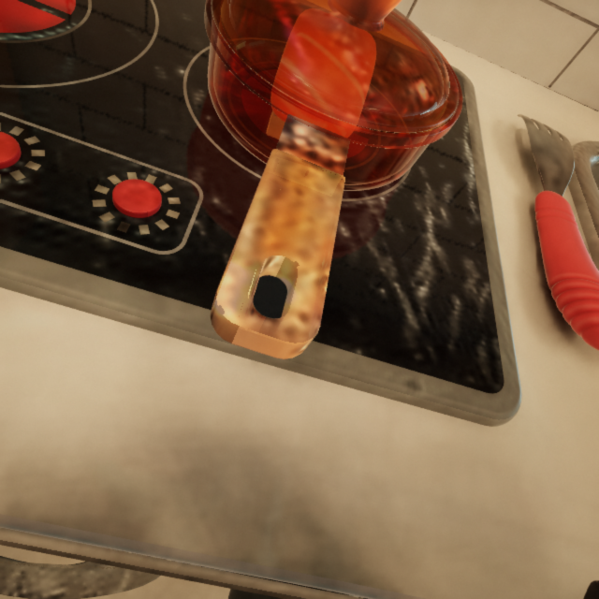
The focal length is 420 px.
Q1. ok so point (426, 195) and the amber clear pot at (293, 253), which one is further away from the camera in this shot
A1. point (426, 195)

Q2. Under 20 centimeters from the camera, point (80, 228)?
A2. Yes

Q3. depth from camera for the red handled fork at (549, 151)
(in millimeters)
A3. 192

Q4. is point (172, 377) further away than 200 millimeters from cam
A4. No

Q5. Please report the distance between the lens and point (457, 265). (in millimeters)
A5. 143

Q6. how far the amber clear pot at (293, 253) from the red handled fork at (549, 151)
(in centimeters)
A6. 16.4

